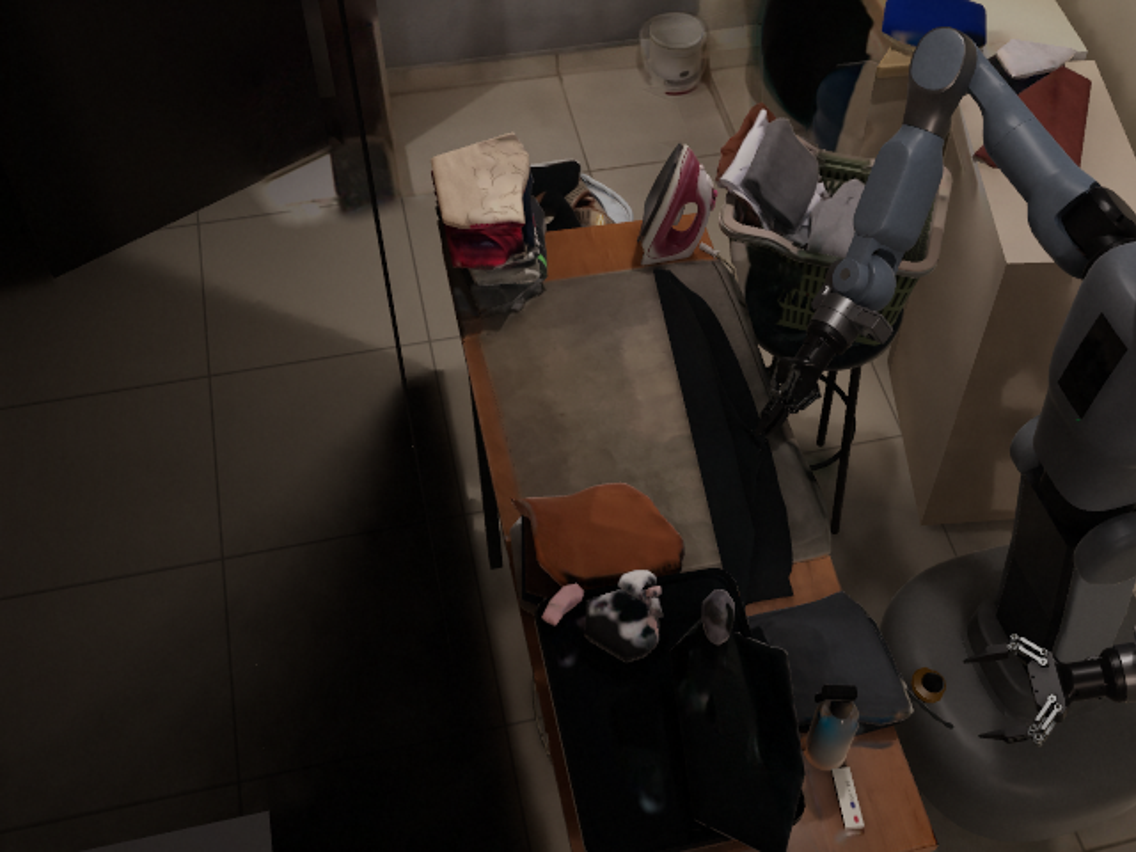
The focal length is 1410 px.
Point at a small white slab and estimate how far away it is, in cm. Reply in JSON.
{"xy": [844, 799], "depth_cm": 182.6}
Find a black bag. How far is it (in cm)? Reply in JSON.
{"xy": [742, 717], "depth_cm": 168.3}
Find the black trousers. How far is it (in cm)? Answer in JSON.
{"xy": [749, 499], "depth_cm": 208.8}
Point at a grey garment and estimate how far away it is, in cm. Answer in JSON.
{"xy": [771, 181], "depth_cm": 247.0}
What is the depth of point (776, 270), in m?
2.54
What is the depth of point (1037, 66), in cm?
282.2
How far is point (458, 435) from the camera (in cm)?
331.0
